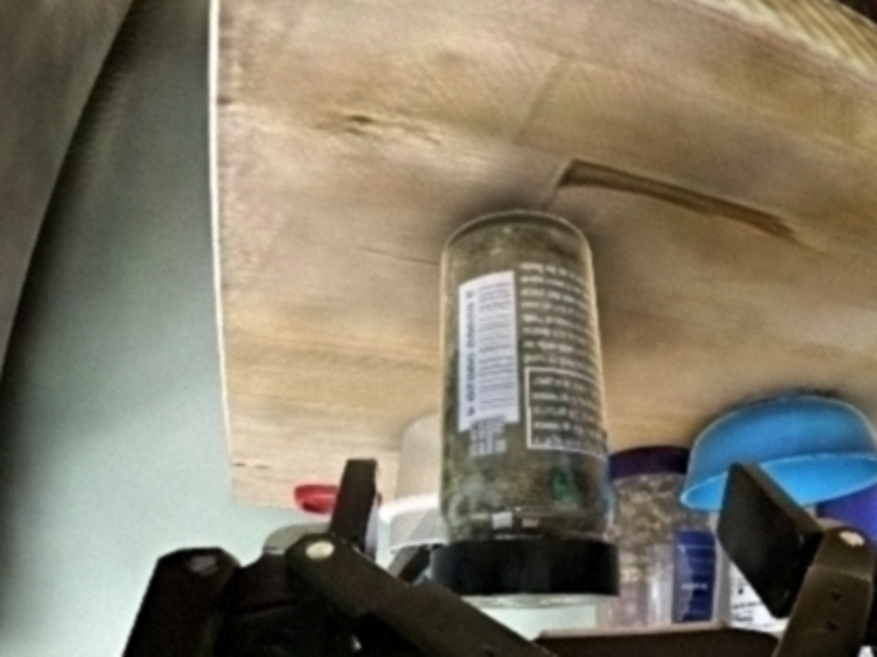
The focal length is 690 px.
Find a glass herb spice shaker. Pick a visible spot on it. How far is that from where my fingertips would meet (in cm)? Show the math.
Where the fingertips would meet: pixel (549, 475), depth ≈ 16.9 cm
Glass herb spice shaker: pixel (529, 410), depth ≈ 16.4 cm
Ahead = object depth − fingertip depth = 16.4 − 16.9 = -0.5 cm
Right of the fingertips ≈ -0.6 cm
Down from the fingertips ≈ -1.6 cm
Straight-line distance = √(ahead² + right² + down²) = √((-0.5)² + (-0.6)² + (-1.6)²) = 1.8 cm
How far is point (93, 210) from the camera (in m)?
0.656
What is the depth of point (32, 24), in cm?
42.7
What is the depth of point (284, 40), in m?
0.133
